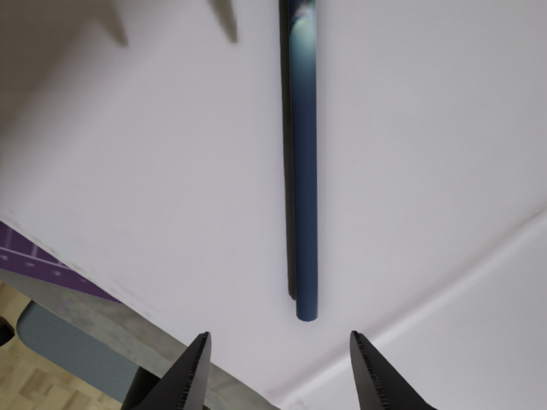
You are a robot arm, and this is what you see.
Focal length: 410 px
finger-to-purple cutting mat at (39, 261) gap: 111 mm
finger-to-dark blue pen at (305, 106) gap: 73 mm
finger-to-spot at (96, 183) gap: 92 mm
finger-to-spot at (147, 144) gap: 85 mm
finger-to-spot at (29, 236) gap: 111 mm
